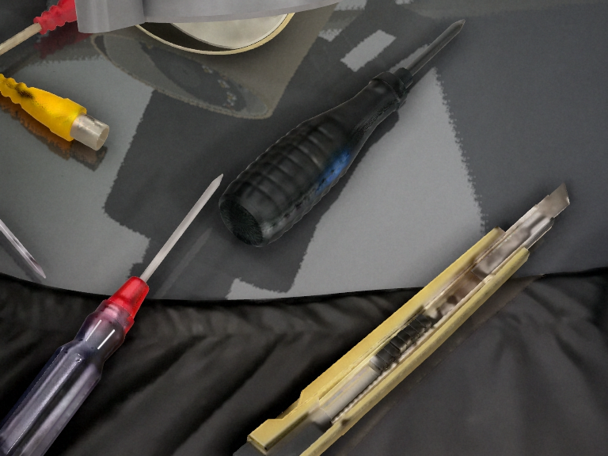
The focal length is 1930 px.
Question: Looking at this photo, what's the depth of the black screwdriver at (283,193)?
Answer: 24.7 in

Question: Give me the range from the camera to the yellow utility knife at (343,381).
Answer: 24.0 in

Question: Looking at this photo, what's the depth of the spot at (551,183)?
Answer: 26.4 in

